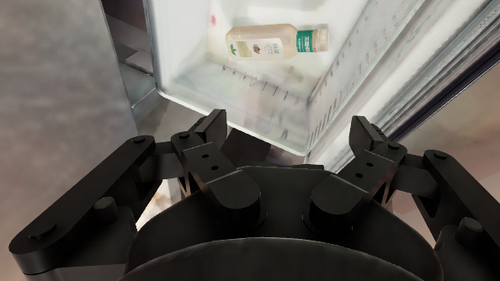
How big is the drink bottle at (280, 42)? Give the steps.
True size ~ 17.4 cm
Endpoints: (225, 42), (315, 42)
Size in pixels = 315 - 225 = 90 px
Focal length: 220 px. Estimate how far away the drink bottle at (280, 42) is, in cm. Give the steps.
Depth = focal length * true size / size in pixels = 220 * 17.4 / 90 = 42.5 cm
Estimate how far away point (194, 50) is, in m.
0.484
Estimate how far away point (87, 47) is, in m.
0.227
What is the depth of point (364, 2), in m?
0.371
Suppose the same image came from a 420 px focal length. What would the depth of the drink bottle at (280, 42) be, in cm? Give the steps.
Depth = focal length * true size / size in pixels = 420 * 17.4 / 90 = 81.2 cm
